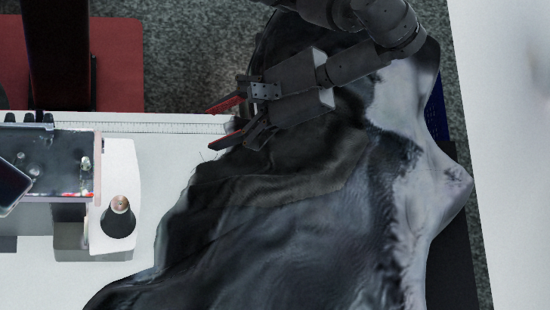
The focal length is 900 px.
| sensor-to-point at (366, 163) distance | 1.67 m. |
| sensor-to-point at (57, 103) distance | 2.54 m. |
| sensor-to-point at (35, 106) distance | 2.56 m. |
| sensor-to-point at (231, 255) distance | 1.59 m. |
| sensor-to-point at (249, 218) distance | 1.64 m. |
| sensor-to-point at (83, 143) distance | 1.52 m. |
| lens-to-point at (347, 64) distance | 1.29 m. |
